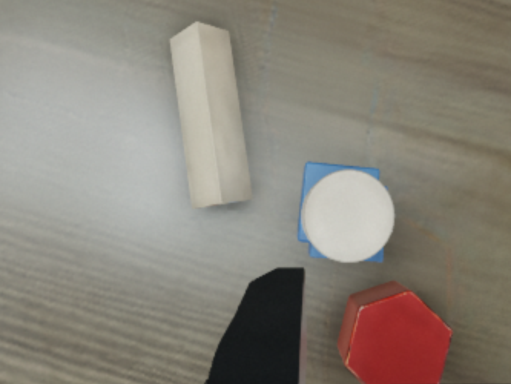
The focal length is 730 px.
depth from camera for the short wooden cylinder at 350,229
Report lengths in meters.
about 0.229 meters
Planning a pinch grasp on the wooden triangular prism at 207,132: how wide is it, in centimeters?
about 2.6 centimeters
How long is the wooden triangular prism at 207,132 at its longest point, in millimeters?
about 76 millimeters
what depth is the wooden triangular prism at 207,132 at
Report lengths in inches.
about 11.7 inches
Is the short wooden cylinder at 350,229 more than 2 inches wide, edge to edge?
no
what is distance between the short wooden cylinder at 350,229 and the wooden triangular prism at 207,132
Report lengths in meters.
about 0.094 meters
